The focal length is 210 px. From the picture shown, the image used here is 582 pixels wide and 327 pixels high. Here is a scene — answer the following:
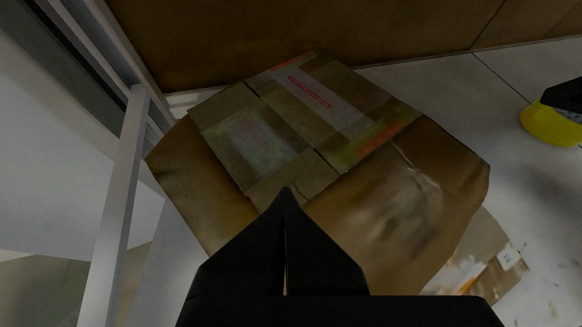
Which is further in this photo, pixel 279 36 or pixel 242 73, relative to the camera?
pixel 242 73

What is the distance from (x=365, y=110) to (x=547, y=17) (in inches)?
25.57

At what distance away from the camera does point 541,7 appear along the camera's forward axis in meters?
0.478

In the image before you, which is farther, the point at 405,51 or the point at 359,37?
the point at 405,51

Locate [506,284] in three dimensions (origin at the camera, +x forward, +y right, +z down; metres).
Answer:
(0.231, 0.235, 0.133)

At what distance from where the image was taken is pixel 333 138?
0.237 metres

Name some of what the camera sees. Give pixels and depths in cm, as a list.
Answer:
- brown cardboard box (309, 111): 26.1 cm

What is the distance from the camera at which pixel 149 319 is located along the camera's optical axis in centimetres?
23.6

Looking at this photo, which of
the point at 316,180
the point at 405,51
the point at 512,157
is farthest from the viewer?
the point at 405,51

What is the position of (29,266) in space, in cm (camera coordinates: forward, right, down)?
(114.2, -141.2, 55.8)

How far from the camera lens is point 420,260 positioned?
0.184 metres

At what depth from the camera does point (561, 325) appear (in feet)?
0.773

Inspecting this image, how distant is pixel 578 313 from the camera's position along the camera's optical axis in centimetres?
24.1

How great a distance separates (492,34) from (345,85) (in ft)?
1.641

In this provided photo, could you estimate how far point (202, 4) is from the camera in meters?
0.330

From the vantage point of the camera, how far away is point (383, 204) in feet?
0.651

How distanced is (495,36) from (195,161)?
729 mm

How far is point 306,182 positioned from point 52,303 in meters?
1.623
